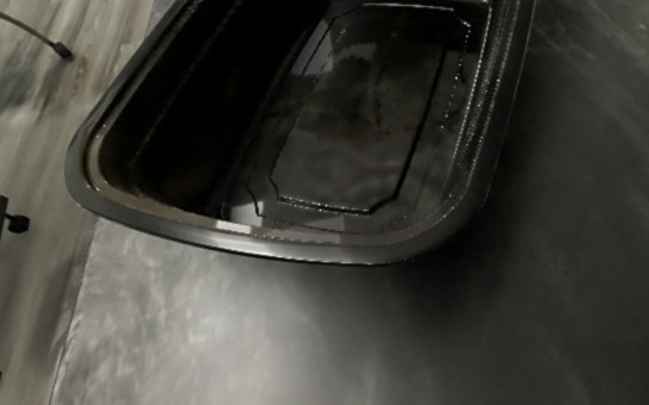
depth check: the black plastic container located at (390, 79) beyond the point at (415, 201)?
Yep

Camera distance of the chair located at (66, 54)? I need it in cm.
216.0

Estimate depth: the point at (557, 144). I need it in cm.
16.4

